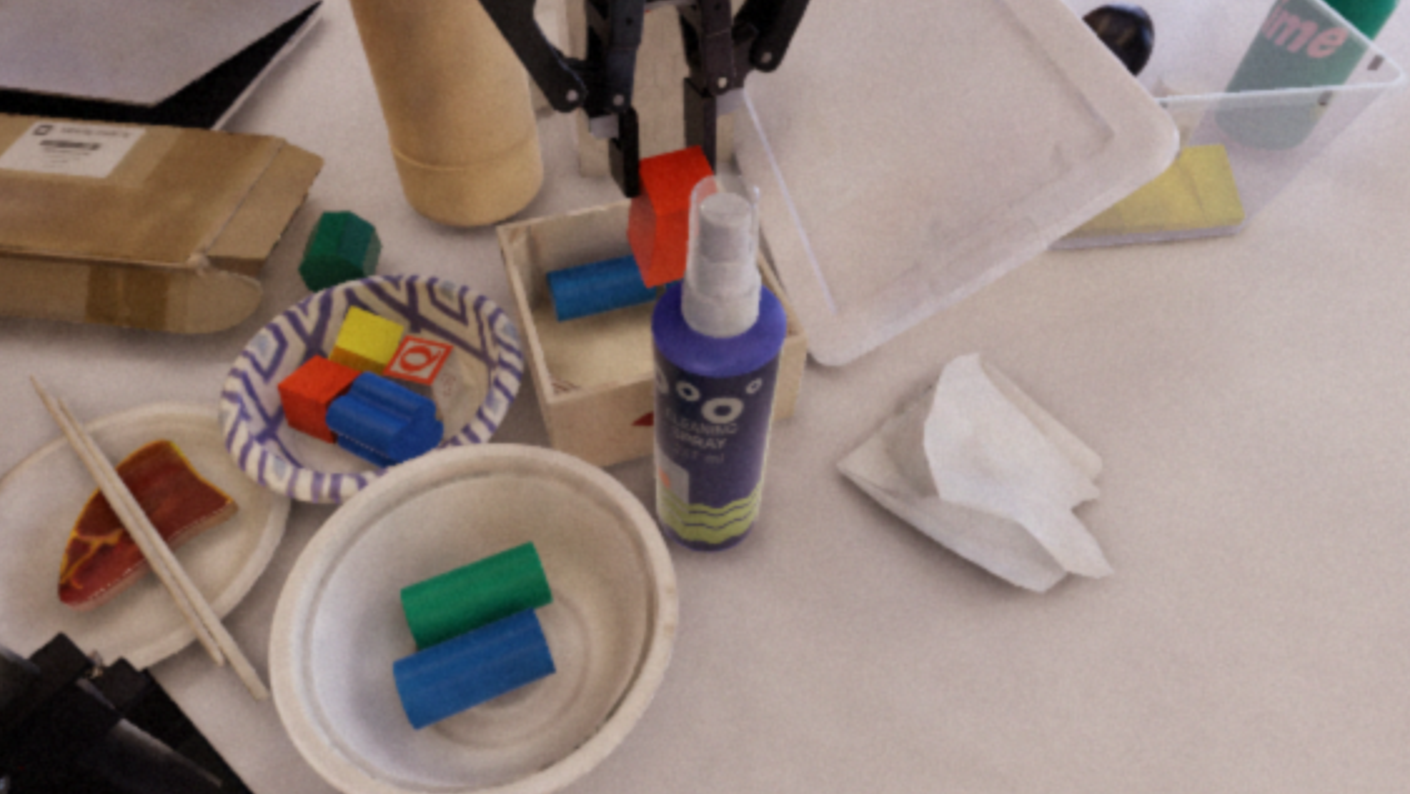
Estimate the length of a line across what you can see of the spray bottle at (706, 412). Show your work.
True size: about 4.8 cm
Opposite edges: (654, 412), (773, 412)
Apparent size = 773 - 654 = 119 px
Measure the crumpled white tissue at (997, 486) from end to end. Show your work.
True size: about 12.3 cm
Opposite edges: (904, 407), (1101, 575)
Apparent size = sqrt((1101 - 904)^2 + (575 - 407)^2) = 259 px
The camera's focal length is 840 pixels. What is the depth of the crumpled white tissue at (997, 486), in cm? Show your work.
Distance = focal length * true size / apparent size = 840 * 12.3 / 259 = 39.9 cm
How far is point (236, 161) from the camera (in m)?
0.52
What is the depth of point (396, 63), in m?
0.46
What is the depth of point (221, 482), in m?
0.43
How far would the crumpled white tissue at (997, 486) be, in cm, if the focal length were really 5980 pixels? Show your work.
Distance = focal length * true size / apparent size = 5980 * 12.3 / 259 = 284.0 cm
